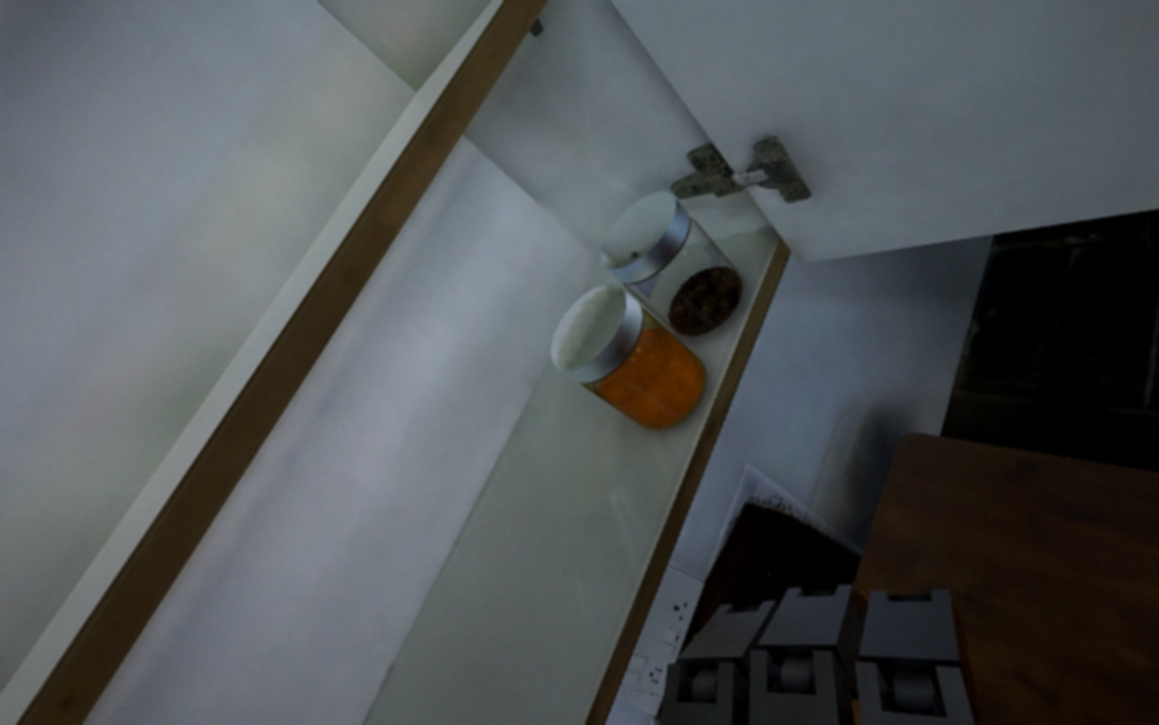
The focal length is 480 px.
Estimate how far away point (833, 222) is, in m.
0.393
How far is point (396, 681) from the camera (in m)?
0.513
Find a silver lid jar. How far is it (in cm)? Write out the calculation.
Position in the image: (663, 394)
Edge pixels: (625, 415), (681, 342)
Size in the image = √((681 - 625)² + (415 - 342)²) = 92 px
True size ≈ 7.8 cm
Depth = focal length × true size / size in the image = 480 × 7.8 / 92 = 40.7 cm
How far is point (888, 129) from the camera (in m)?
0.306
